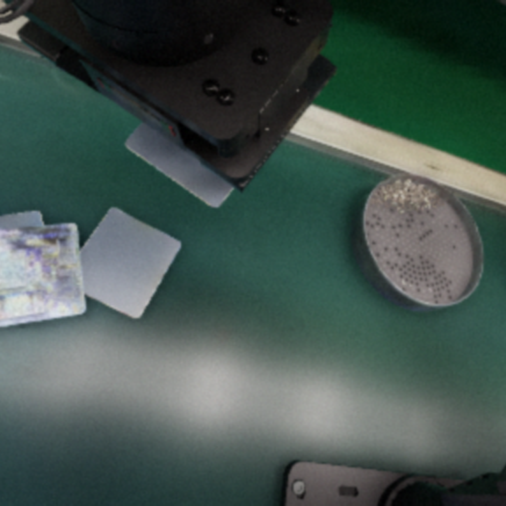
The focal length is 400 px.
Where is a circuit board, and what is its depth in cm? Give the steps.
Pixel: (9, 269)
Edges: (24, 226), (34, 321)
Apparent size = √((34 − 24)² + (321 − 226)²) = 96 px
Physical size ≈ 6.5 cm
Depth = focal length × physical size / apparent size = 400 × 6.5 / 96 = 27.1 cm
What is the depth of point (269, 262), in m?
0.333
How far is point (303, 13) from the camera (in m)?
0.139
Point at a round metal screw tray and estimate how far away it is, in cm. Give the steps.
Pixel: (440, 245)
Edges: (367, 195), (469, 296)
Apparent size = √((469 − 367)² + (296 − 195)²) = 144 px
Physical size ≈ 13.0 cm
Depth = focal length × physical size / apparent size = 400 × 13.0 / 144 = 36.1 cm
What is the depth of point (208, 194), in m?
0.224
